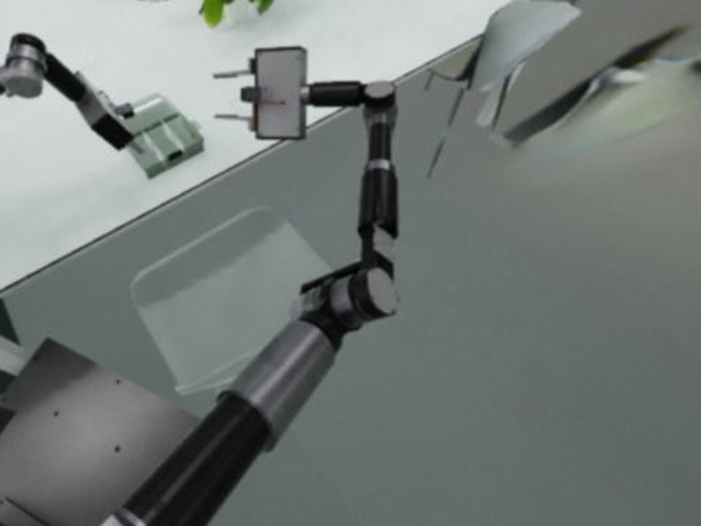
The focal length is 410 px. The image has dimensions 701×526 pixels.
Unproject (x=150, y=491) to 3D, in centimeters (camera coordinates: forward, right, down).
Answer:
(27.6, -13.8, 15.5)

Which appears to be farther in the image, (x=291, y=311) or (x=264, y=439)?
(x=291, y=311)

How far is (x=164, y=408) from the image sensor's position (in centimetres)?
101.1

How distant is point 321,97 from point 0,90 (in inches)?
20.77

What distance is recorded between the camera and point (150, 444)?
97.1 centimetres

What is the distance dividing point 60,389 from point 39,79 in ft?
2.629

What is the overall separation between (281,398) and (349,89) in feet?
1.634

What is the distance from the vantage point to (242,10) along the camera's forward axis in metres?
1.162

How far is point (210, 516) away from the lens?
0.970ft

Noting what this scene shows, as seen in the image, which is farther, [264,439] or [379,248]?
[379,248]

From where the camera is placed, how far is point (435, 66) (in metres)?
1.637

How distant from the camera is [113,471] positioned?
0.932 meters

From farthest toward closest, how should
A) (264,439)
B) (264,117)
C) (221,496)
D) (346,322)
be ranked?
1. (264,117)
2. (346,322)
3. (264,439)
4. (221,496)

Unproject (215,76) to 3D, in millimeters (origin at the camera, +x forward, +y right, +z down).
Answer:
(701, -250, -346)

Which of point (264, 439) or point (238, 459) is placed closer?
point (238, 459)

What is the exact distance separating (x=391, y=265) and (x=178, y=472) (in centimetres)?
33.0

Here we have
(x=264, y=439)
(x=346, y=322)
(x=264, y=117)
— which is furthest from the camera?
(x=264, y=117)

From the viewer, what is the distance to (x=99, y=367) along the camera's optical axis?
40.21 inches

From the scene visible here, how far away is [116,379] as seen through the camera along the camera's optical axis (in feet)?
3.335

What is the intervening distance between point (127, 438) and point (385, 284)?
84.7cm

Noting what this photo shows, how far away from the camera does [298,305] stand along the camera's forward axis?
1.781 ft

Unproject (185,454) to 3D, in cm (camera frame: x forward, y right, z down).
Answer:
(30.2, -12.4, 14.1)

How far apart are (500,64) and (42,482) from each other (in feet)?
5.580
